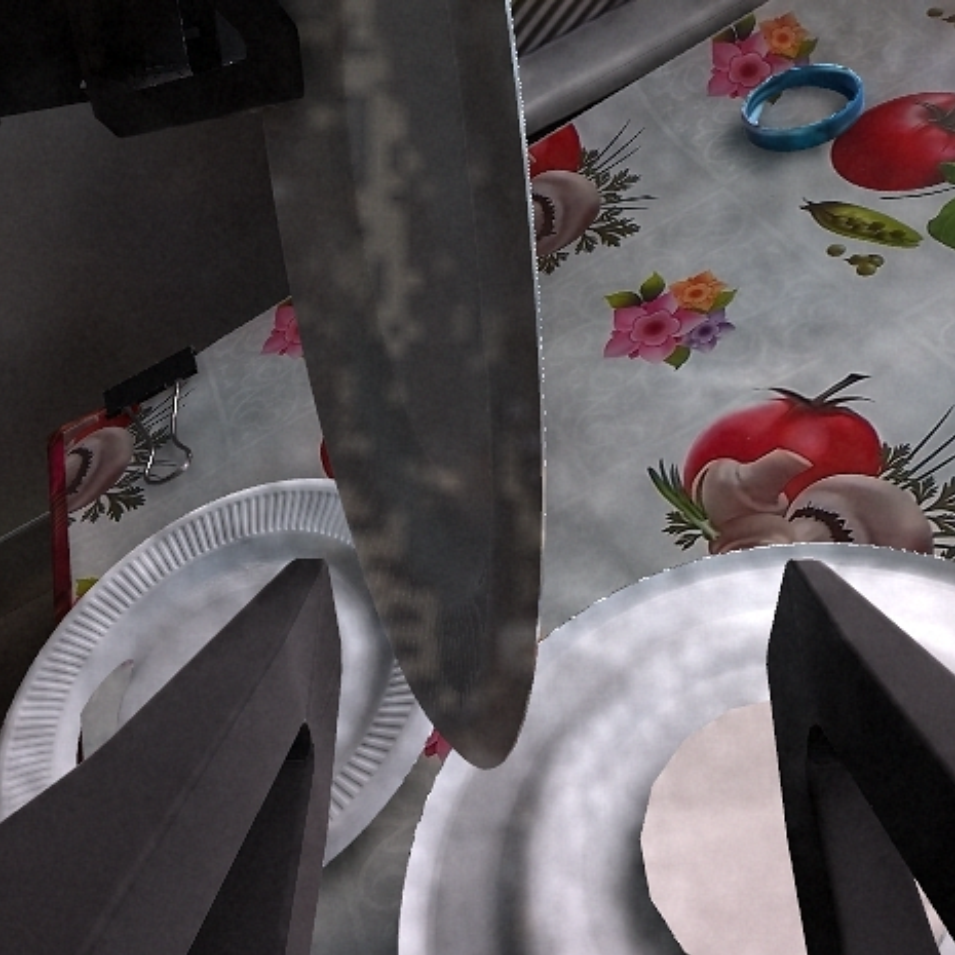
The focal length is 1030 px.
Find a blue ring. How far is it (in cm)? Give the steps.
Position in the image: (832, 79)
Opposite edges: (741, 123), (862, 93)
Apparent size = sqrt((862 - 741)**2 + (123 - 93)**2) = 125 px
Physical size ~ 5.5 cm
Depth = focal length * physical size / apparent size = 1030 * 5.5 / 125 = 45.3 cm
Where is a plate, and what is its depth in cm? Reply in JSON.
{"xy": [436, 243], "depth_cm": 15.2}
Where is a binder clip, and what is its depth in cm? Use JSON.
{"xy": [187, 364], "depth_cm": 52.6}
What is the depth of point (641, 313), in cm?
43.8
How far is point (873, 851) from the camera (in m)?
0.084
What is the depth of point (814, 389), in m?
0.377
